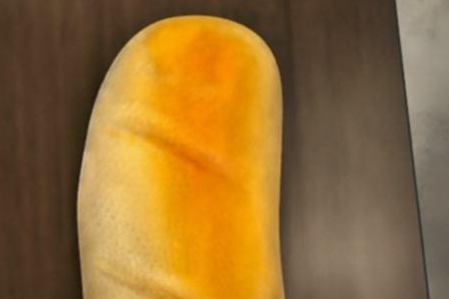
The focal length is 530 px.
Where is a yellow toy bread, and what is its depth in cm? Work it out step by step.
Location: (177, 194)
Edge pixels: (79, 256), (279, 253)
Span in pixels = sqrt((279 - 79)^2 + (256 - 253)^2) = 200 px
Physical span: about 3.0 cm
Depth = focal length * physical span / span in pixels = 530 * 3.0 / 200 = 8.0 cm
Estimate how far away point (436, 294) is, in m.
0.806
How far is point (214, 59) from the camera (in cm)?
7.8
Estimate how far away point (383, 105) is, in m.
0.098
